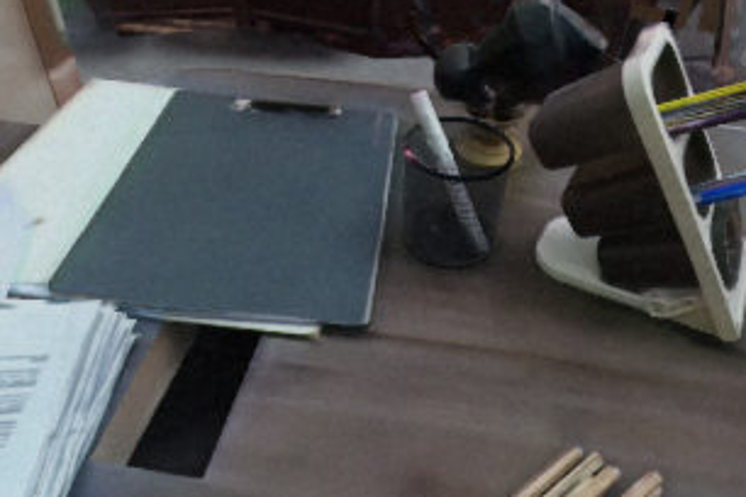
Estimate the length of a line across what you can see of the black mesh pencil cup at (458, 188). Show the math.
Real size ~ 13.1 cm
Opposite edges: (456, 269), (460, 117)
Size in pixels = sqrt((460 - 456)**2 + (269 - 117)**2) = 152 px
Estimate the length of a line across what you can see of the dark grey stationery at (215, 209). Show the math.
Real size ~ 24.0 cm
Opposite edges: (104, 198), (384, 228)
Size in pixels = sqrt((384 - 104)**2 + (228 - 198)**2) = 282 px
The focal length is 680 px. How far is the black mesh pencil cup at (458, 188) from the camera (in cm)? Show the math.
Distance from the camera = focal length * real size / size in pixels = 680 * 13.1 / 152 = 58.6 cm
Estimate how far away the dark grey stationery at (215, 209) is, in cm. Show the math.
Distance from the camera = focal length * real size / size in pixels = 680 * 24.0 / 282 = 57.9 cm
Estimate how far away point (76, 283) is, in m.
0.506
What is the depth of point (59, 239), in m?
0.553
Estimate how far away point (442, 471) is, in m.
0.432
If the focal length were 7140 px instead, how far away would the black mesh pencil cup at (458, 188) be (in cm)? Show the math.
Distance from the camera = focal length * real size / size in pixels = 7140 * 13.1 / 152 = 615.4 cm
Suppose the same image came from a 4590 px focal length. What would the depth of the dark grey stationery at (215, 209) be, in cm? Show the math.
Distance from the camera = focal length * real size / size in pixels = 4590 * 24.0 / 282 = 390.6 cm
